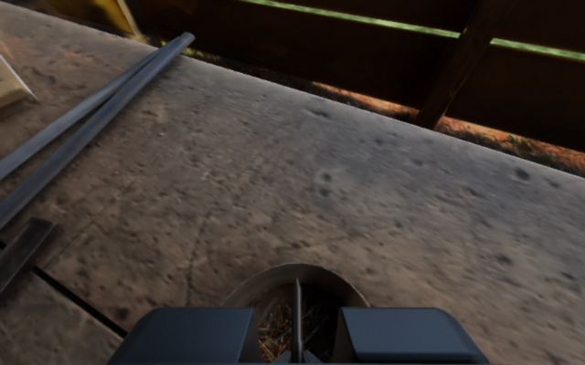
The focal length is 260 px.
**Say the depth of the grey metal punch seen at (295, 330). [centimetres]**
Close to 14.0 cm.

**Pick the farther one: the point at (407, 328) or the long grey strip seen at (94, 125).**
My answer is the long grey strip seen at (94, 125).

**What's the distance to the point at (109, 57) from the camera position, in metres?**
0.409 m, roughly.

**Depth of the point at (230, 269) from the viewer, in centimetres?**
About 22.1 cm.

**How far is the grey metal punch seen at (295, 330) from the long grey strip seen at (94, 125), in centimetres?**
I get 32.0 cm.

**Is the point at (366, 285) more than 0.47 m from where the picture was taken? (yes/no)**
No.

